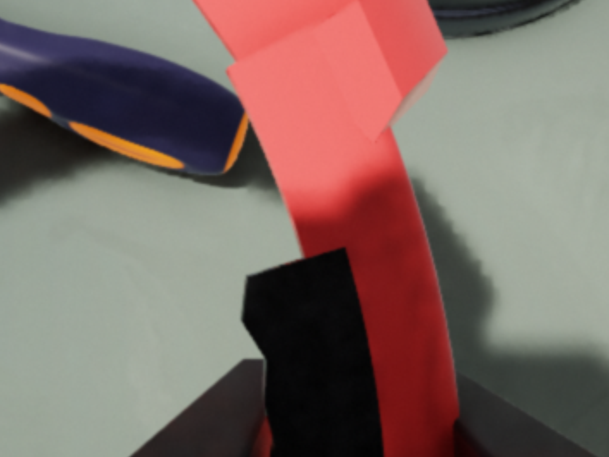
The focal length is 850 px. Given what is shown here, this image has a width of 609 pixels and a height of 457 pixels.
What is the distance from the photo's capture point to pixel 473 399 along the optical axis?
92 millimetres

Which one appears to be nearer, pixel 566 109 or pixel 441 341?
pixel 441 341

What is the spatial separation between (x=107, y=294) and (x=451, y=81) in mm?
156

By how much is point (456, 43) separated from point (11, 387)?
210 mm

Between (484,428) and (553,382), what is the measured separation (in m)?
0.244

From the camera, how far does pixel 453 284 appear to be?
31.4cm

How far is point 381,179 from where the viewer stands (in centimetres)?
8.4

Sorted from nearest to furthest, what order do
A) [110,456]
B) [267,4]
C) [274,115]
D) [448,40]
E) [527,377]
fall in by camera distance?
1. [274,115]
2. [267,4]
3. [110,456]
4. [527,377]
5. [448,40]

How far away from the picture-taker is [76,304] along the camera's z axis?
0.279 meters

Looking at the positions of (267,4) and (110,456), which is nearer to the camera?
(267,4)

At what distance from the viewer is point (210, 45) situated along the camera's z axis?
314 millimetres

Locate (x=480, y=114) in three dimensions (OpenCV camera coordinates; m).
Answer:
(0.068, -0.044, 0.334)

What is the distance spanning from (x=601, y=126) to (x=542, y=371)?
10.3 centimetres

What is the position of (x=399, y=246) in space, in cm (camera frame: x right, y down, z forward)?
(0.9, 0.2, 8.4)

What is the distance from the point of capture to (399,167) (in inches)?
3.35

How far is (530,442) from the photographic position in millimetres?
80

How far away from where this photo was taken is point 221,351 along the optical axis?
287 millimetres
